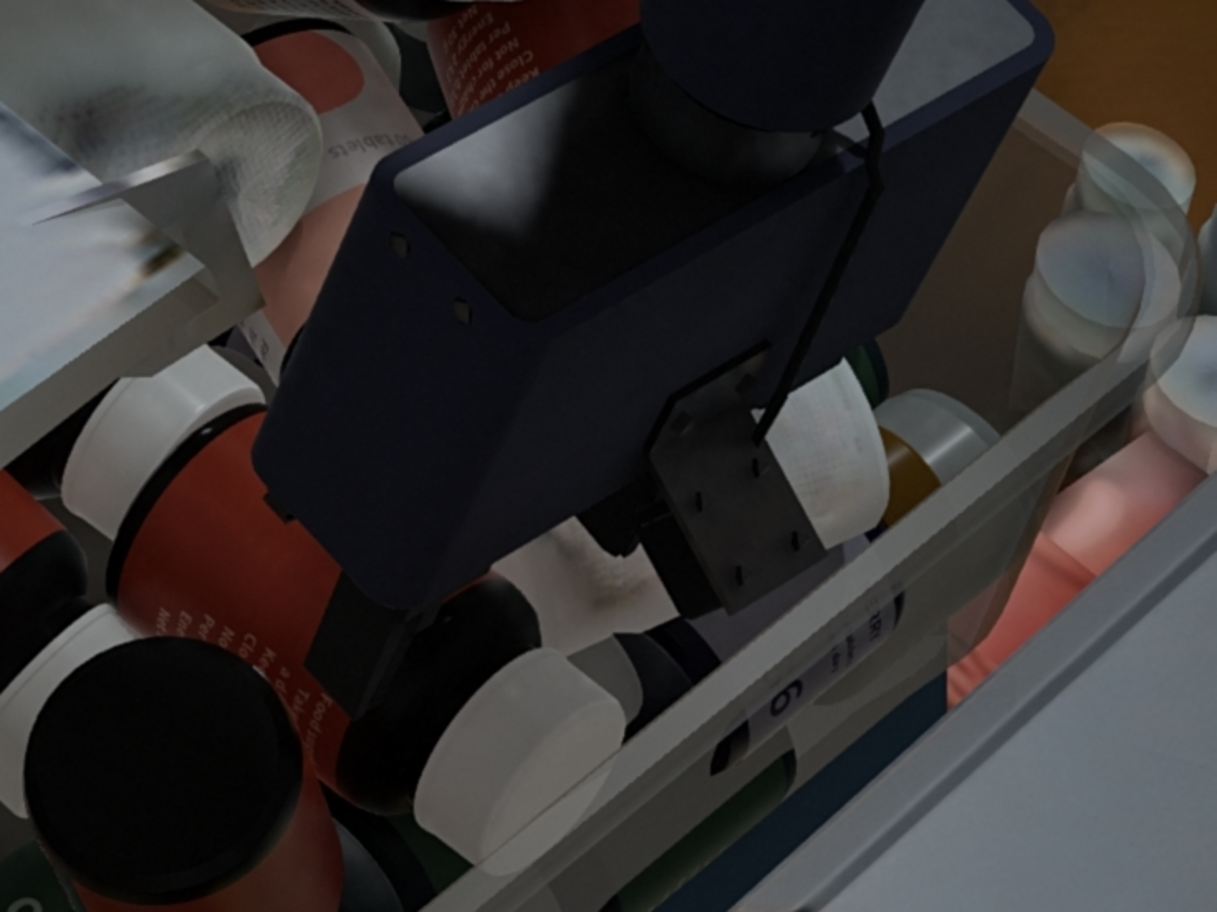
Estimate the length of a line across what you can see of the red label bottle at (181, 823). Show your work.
Physical size ≈ 5.9 cm
Edge pixels: (61, 884), (311, 759)
Size in pixels = √((311 − 61)² + (884 − 759)²) = 280 px
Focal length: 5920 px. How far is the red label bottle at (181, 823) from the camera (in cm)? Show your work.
Distance = focal length × physical size ÷ size in pixels = 5920 × 5.9 ÷ 280 = 124.7 cm
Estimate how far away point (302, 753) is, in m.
1.234
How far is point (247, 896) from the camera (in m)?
1.234
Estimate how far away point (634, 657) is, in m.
1.345
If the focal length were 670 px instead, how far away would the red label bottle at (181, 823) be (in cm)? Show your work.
Distance = focal length × physical size ÷ size in pixels = 670 × 5.9 ÷ 280 = 14.1 cm
